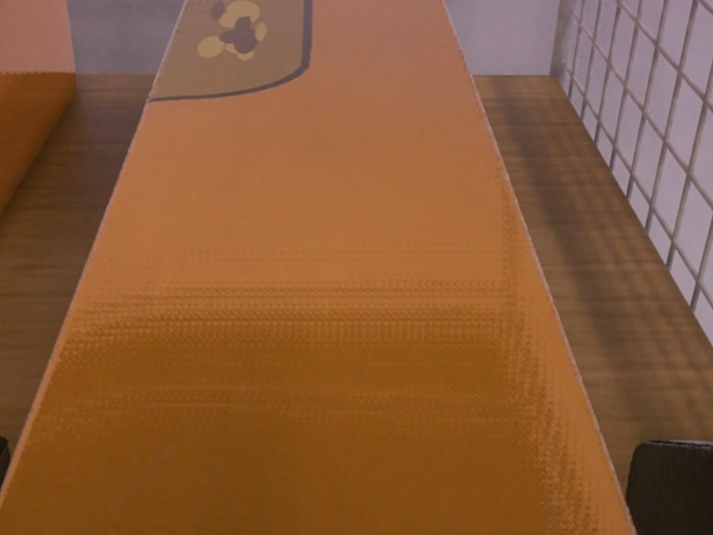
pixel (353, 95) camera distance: 4 inches
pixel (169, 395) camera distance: 3 inches
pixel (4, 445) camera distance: 4 inches
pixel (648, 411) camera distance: 5 inches
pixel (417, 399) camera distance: 3 inches
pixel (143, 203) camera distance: 4 inches
